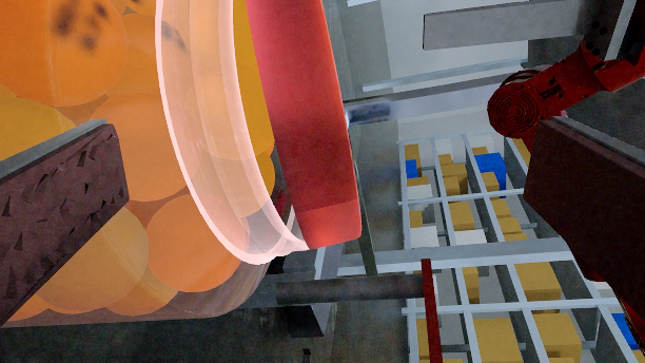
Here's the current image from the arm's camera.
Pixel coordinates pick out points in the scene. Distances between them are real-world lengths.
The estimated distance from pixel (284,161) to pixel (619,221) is 8.1 cm.
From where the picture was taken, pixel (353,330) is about 134.5 cm away.
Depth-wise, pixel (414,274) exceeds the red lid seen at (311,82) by 23.0 cm.
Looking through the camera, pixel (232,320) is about 54.3 cm away.
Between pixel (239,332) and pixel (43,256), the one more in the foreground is pixel (43,256).
